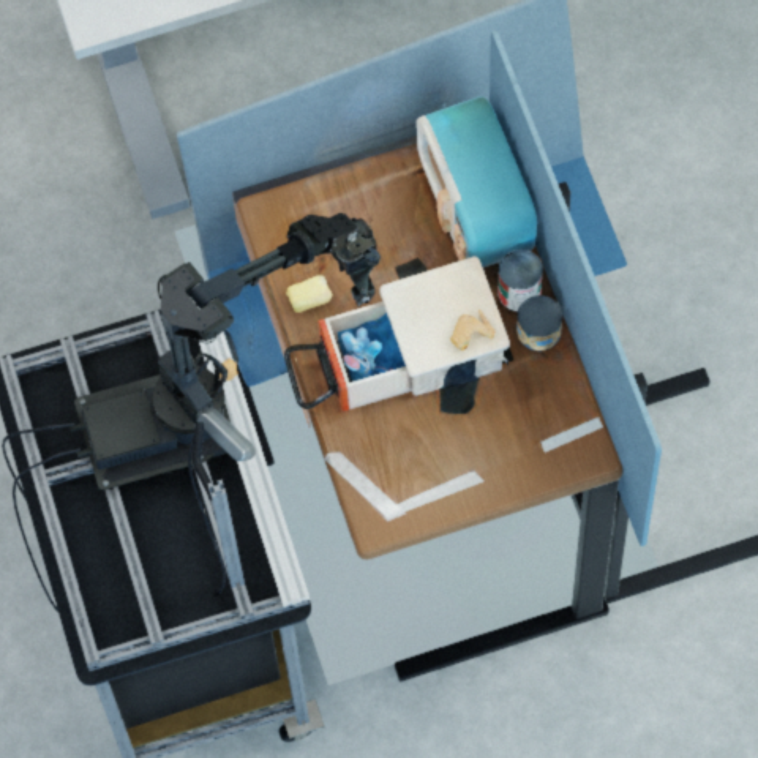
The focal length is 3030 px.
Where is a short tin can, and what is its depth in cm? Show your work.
Location: (534, 322)
Edge pixels: (539, 295), (539, 350)
Span in the image = 350 − 295 = 55 px
Physical span ≈ 7.9 cm
Depth = focal length × physical span / span in the image = 3030 × 7.9 / 55 = 435.2 cm
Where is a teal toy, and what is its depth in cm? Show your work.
Location: (501, 223)
Edge pixels: (436, 198), (517, 168)
Span in the image = √((517 − 436)² + (198 − 168)²) = 86 px
Physical span ≈ 12.5 cm
Depth = focal length × physical span / span in the image = 3030 × 12.5 / 86 = 440.4 cm
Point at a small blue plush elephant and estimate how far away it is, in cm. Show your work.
Location: (360, 357)
Edge pixels: (358, 330), (371, 373)
Span in the image = √((371 − 358)² + (373 − 330)²) = 45 px
Physical span ≈ 6.7 cm
Depth = focal length × physical span / span in the image = 3030 × 6.7 / 45 = 451.1 cm
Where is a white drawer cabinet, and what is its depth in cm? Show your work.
Location: (427, 343)
Edge pixels: (429, 270), (473, 404)
Span in the image = √((473 − 429)² + (404 − 270)²) = 141 px
Physical span ≈ 20.5 cm
Depth = focal length × physical span / span in the image = 3030 × 20.5 / 141 = 440.5 cm
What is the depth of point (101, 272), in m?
5.203
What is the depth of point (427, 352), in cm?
428.4
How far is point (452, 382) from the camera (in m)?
4.363
